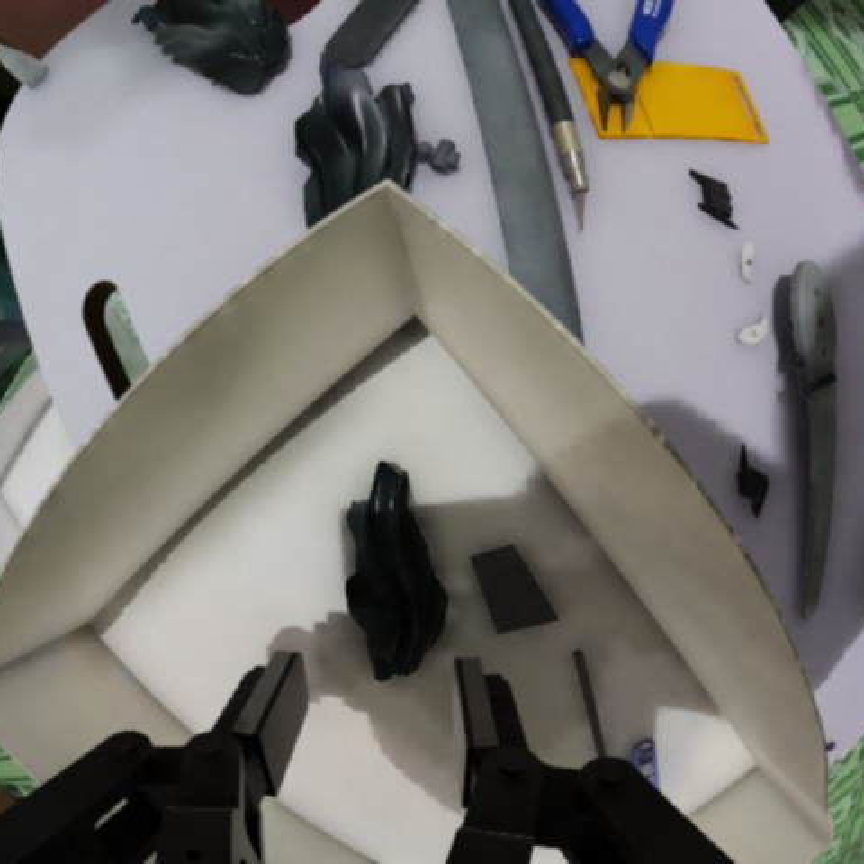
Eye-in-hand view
gap fingertips the hobby knife - 210 mm.
alignment offset from the gripper axis to the flat yellow plate - Right by 119 mm, then up by 199 mm.
jaw tips to the flat yellow plate forward along the gripper's pointing direction - 40 mm.
fingertip-to-spot at (x=317, y=162) displacement - Left by 20 mm, then up by 150 mm, then forward by 32 mm.
the spot at (x=438, y=405) alignment move from the gripper axis - Right by 17 mm, then up by 74 mm.
shift to point the jaws at the spot at (x=668, y=204) - Right by 99 mm, then up by 147 mm.
